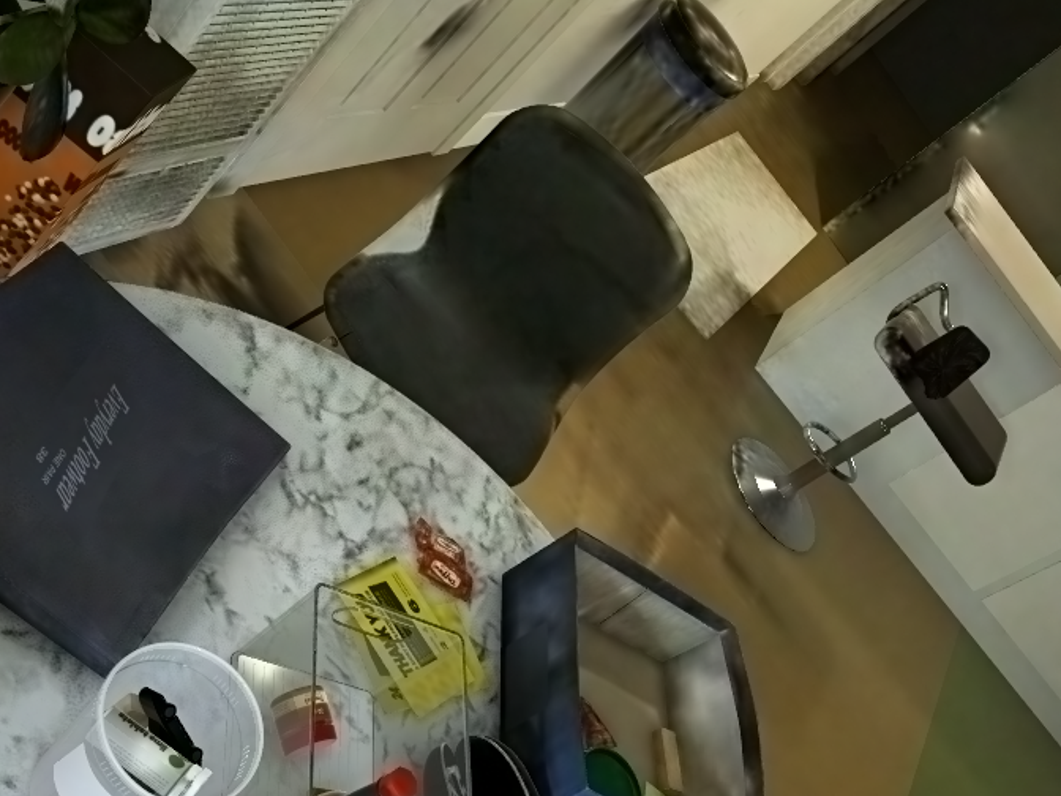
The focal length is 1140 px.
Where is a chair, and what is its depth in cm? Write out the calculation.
Location: (510, 315)
Opposite edges: (415, 206), (601, 369)
Span in pixels = sqrt((601 - 415)^2 + (369 - 206)^2) = 247 px
Physical span: about 43.3 cm
Depth = focal length * physical span / span in pixels = 1140 * 43.3 / 247 = 199.8 cm
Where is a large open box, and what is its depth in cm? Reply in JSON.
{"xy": [659, 670], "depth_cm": 140.0}
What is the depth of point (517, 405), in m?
1.941
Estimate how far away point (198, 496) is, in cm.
98.7
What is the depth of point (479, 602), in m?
1.222
